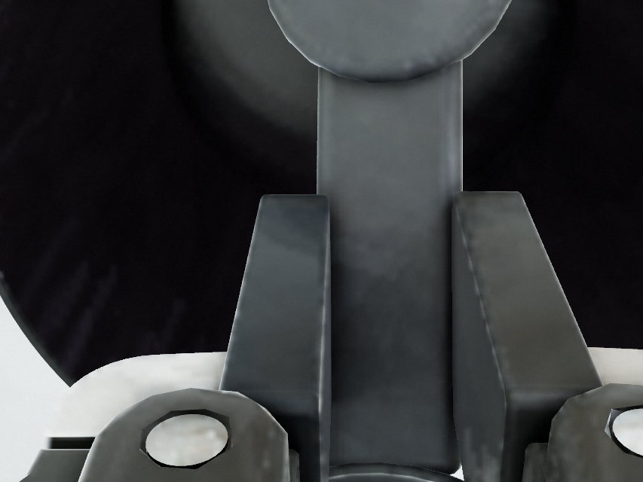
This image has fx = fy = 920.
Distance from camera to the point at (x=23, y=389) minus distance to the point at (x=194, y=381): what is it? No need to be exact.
9 in
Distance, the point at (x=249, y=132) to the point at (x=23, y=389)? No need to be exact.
5 in
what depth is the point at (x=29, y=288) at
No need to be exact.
7 in
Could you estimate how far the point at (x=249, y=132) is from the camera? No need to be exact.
10 in
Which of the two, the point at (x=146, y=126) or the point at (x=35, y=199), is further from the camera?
the point at (x=146, y=126)
